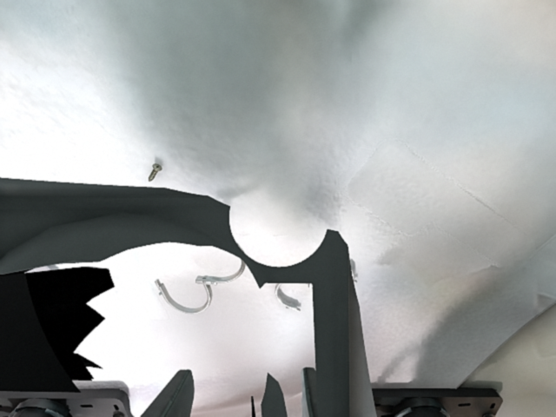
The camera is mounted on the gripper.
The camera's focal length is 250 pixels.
Guess how far the point at 467,33 is from the lens. Reply in plain English. From the lens, the point at 467,33 is about 5.6 inches away.
Tell me how far into the scene the point at 112,102 sits, measured from the camera. Reply in plain English. The depth of the point at 112,102 is 6.8 inches.
Which is nearer in depth, the point at 433,171 or the point at 236,372? Reply in plain English. Checking the point at 433,171 against the point at 236,372, the one with less depth is the point at 433,171.
Distance of the point at 82,95 from camera < 10 inches? Yes
Tell me how far into the scene the point at 314,289 sits, measured from the camera. Reply in plain English. The camera is separated from the point at 314,289 by 0.7 inches.
How much distance separates the camera from the point at 228,273? Reply in plain English. The distance between the lens and the point at 228,273 is 9.8 inches.
Report the point-to-point distance between the point at 82,95 and the point at 228,273. Reply in plain English. The distance from the point at 82,95 to the point at 228,273 is 7.2 inches.
